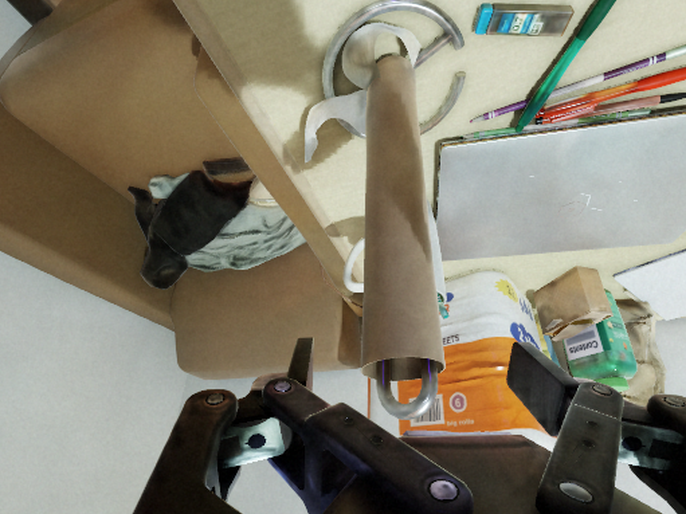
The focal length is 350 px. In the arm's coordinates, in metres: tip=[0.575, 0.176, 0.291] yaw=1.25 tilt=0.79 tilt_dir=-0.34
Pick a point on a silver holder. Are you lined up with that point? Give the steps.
Silver holder: at (415, 4)
Where the gripper would land if it went straight down: (389, 22)
Error right in the image ≈ 0.018 m
Error up in the image ≈ 0.018 m
Image right, in the arm's axes = (cos(yaw), sin(yaw)) = (cos(1.25), sin(1.25)) = (0.315, 0.949)
Image up, in the arm's axes = (-sin(yaw), cos(yaw)) = (-0.949, 0.315)
Move = error right × image right + error up × image up = 0.018 × (0.315, 0.949) + 0.018 × (-0.949, 0.315) = (-0.011, 0.023) m
Target = tip + move = (0.575, 0.176) + (-0.011, 0.023) = (0.564, 0.199) m
Length of the move = √((-0.011)² + 0.023²) = 0.025 m
Lined up (within 0.02 m)? 0.025 ≥ 0.02, so no
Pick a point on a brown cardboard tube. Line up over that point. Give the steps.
Brown cardboard tube: at (391, 155)
Where the gripper would land if it went straight down: (389, 22)
Error right in the image ≈ 0.000 m
Error up in the image ≈ -0.020 m
Image right, in the arm's axes = (cos(yaw), sin(yaw)) = (cos(1.25), sin(1.25)) = (0.315, 0.949)
Image up, in the arm's axes = (-sin(yaw), cos(yaw)) = (-0.949, 0.315)
Move = error right × image right + error up × image up = 0.000 × (0.315, 0.949) + (-0.020) × (-0.949, 0.315) = (0.019, -0.006) m
Target = tip + move = (0.575, 0.176) + (0.019, -0.006) = (0.594, 0.170) m
Length of the move = √(0.019² + (-0.006)²) = 0.01992 m
Lined up to begin with (within 0.02 m)? 0.01992 < 0.02, so yes
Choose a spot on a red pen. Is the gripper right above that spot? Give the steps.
Red pen: at (677, 75)
Where the gripper would land if it went straight down: (389, 22)
Error right in the image ≈ 0.268 m
Error up in the image ≈ -0.025 m
Image right, in the arm's axes = (cos(yaw), sin(yaw)) = (cos(1.25), sin(1.25)) = (0.315, 0.949)
Image up, in the arm's axes = (-sin(yaw), cos(yaw)) = (-0.949, 0.315)
Move = error right × image right + error up × image up = 0.268 × (0.315, 0.949) + (-0.025) × (-0.949, 0.315) = (0.108, 0.246) m
Target = tip + move = (0.575, 0.176) + (0.108, 0.246) = (0.683, 0.422) m
Length of the move = √(0.108² + 0.246²) = 0.269 m
Lined up (within 0.02 m)? 0.269 ≥ 0.02, so no
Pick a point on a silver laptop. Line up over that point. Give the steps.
Silver laptop: at (572, 204)
Where the gripper would land if it went straight down: (389, 22)
Error right in the image ≈ 0.264 m
Error up in the image ≈ -0.182 m
Image right, in the arm's axes = (cos(yaw), sin(yaw)) = (cos(1.25), sin(1.25)) = (0.315, 0.949)
Image up, in the arm's axes = (-sin(yaw), cos(yaw)) = (-0.949, 0.315)
Move = error right × image right + error up × image up = 0.264 × (0.315, 0.949) + (-0.182) × (-0.949, 0.315) = (0.256, 0.193) m
Target = tip + move = (0.575, 0.176) + (0.256, 0.193) = (0.831, 0.369) m
Length of the move = √(0.256² + 0.193²) = 0.321 m
Lined up to begin with (within 0.02 m)? 0.321 ≥ 0.02, so no
